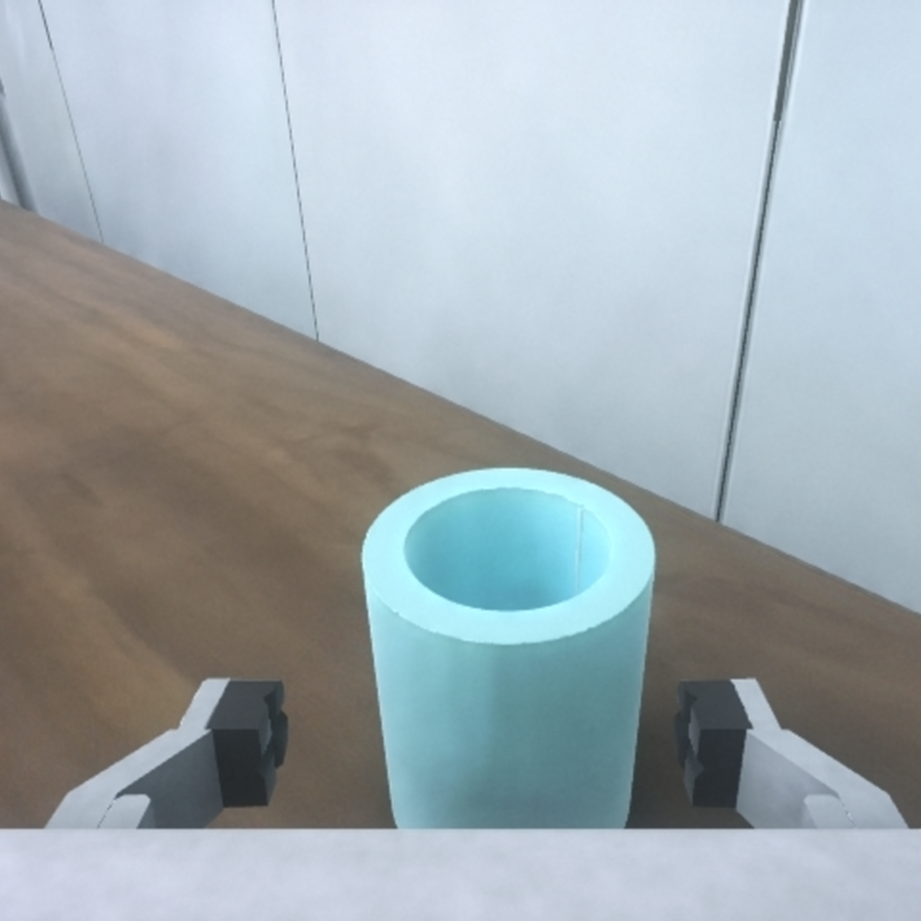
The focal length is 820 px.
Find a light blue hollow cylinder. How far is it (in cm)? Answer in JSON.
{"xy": [545, 726], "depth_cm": 16.4}
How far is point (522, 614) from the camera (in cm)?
15.8
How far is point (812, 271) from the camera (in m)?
0.329
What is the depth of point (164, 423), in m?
0.404
